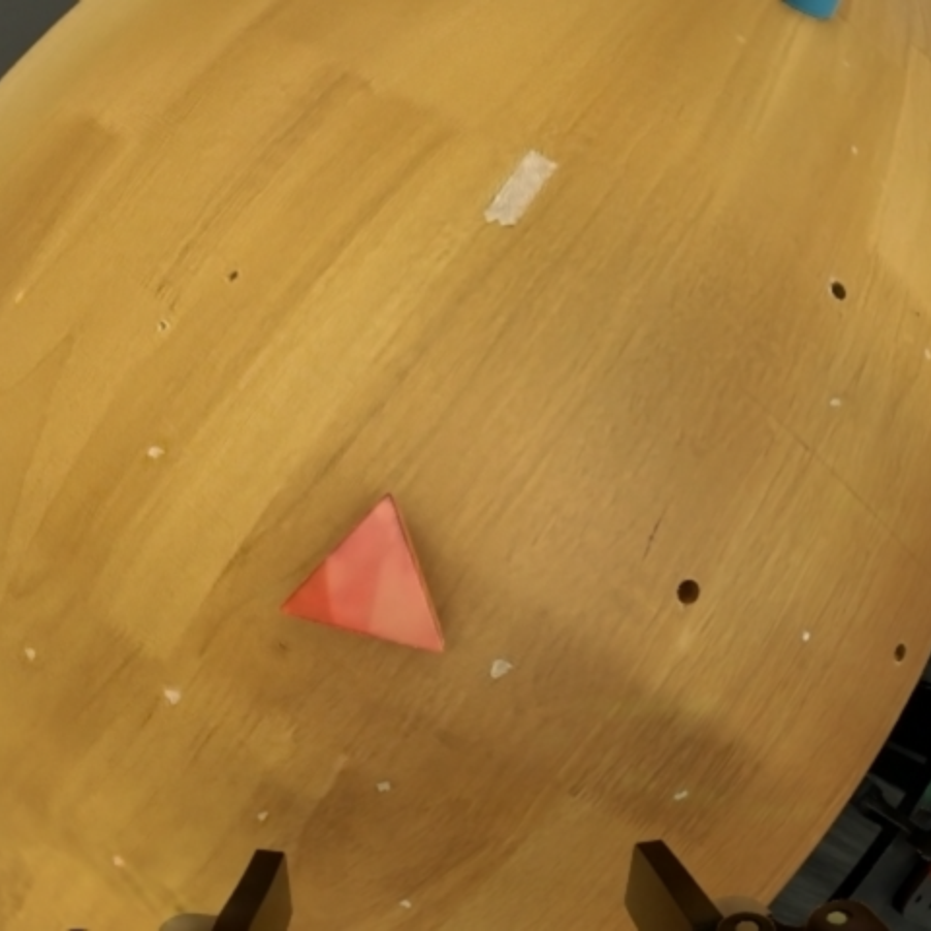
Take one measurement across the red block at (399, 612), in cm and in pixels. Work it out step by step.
Physical span: about 4.1 cm
Edge pixels: (333, 550), (441, 651)
Span in pixels = sqrt((441 - 333)^2 + (651 - 550)^2) = 148 px
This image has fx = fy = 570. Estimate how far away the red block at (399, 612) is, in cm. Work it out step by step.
Distance = focal length * physical span / span in pixels = 570 * 4.1 / 148 = 15.8 cm
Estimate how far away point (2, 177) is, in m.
0.21
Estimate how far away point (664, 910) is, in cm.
8.7
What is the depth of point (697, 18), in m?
0.22
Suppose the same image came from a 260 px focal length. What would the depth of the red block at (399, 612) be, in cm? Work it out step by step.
Distance = focal length * physical span / span in pixels = 260 * 4.1 / 148 = 7.2 cm
